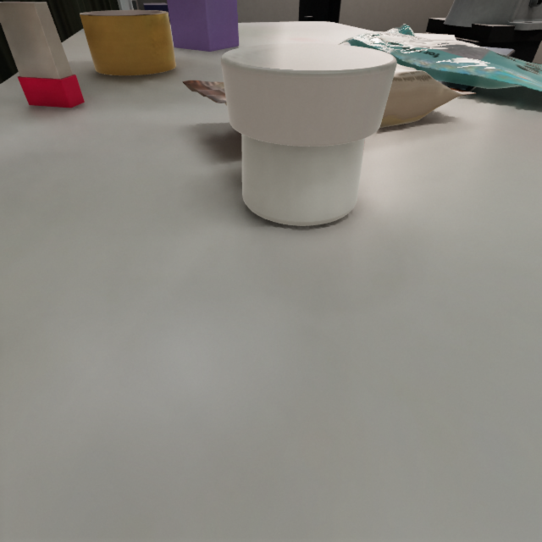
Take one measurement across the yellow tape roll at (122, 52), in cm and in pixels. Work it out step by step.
Physical size ≈ 8.4 cm
Edges: (88, 44), (172, 39)
Size in pixels = √((172 − 88)² + (44 − 39)²) = 84 px
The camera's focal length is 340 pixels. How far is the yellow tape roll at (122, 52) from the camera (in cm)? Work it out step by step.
Distance from the camera = focal length × physical size / size in pixels = 340 × 8.4 / 84 = 34.0 cm
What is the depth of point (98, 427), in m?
0.075
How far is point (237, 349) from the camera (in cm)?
9.1
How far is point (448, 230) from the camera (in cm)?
13.5
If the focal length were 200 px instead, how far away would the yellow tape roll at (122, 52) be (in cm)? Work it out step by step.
Distance from the camera = focal length × physical size / size in pixels = 200 × 8.4 / 84 = 20.0 cm
